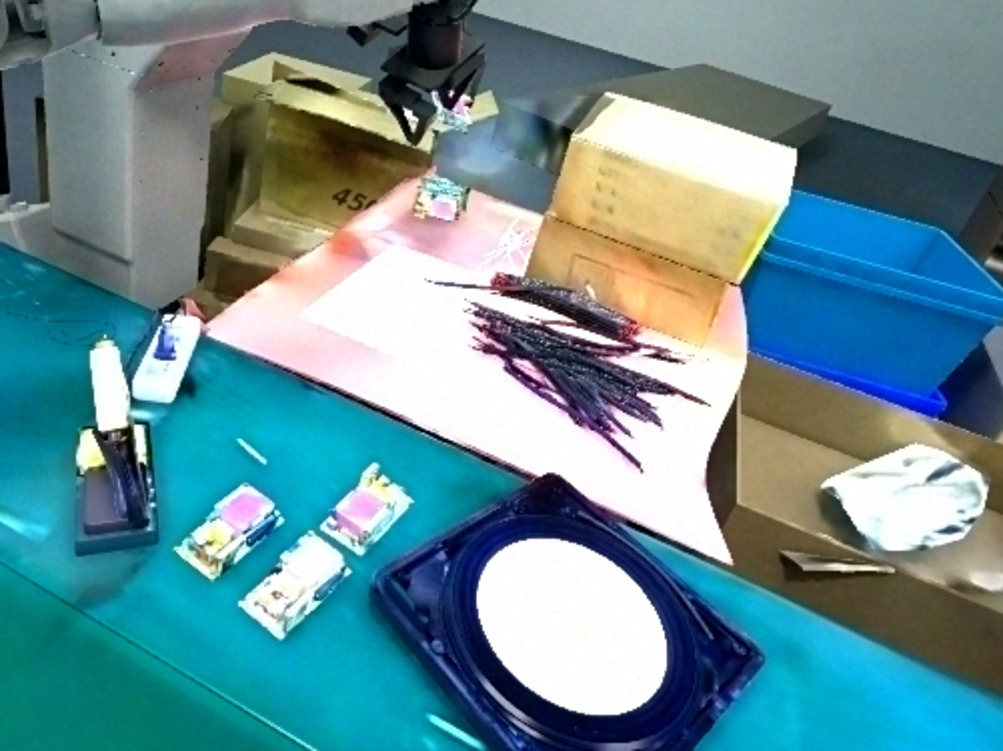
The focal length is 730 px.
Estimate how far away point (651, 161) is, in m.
1.027
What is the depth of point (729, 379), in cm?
105.4
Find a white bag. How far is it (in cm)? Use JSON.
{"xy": [935, 499], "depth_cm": 120.4}
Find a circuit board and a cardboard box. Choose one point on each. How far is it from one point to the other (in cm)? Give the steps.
Circuit board: pixel (327, 567), depth ≈ 63.0 cm
Cardboard box: pixel (657, 187), depth ≈ 103.8 cm
Offset across the image ≈ 55.5 cm
Depth offset = 103.8 − 63.0 = 40.8 cm
Straight-line distance = √(offset across the image² + depth offset²) = √(55.5² + 40.8²) = 68.9 cm
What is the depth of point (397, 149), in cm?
173.7
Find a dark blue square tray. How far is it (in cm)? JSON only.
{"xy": [541, 601], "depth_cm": 63.6}
